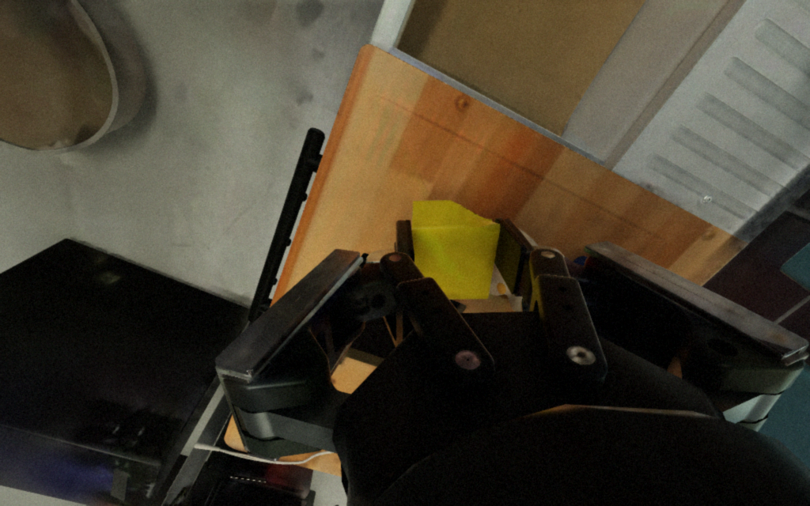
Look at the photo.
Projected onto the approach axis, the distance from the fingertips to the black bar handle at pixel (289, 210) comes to 0.116 meters.
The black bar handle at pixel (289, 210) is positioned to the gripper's left.
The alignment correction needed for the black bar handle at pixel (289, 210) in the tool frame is 0.115 meters left and 0.029 meters down.
